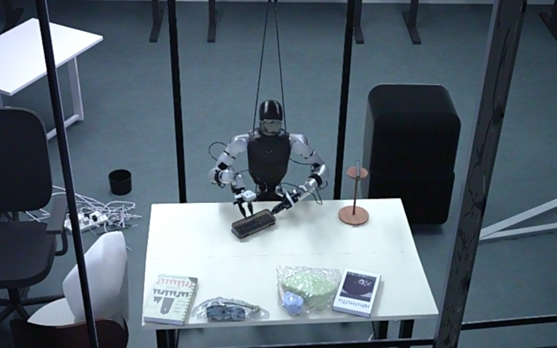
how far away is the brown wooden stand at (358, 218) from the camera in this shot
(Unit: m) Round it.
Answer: 3.8 m
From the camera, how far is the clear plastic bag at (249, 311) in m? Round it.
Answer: 3.2 m
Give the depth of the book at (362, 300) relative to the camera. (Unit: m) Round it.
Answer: 3.3 m
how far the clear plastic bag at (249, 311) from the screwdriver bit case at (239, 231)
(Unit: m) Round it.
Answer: 0.5 m
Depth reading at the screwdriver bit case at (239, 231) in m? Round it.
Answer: 3.7 m
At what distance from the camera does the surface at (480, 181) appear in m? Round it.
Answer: 2.8 m
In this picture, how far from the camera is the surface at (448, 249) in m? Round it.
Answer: 4.9 m
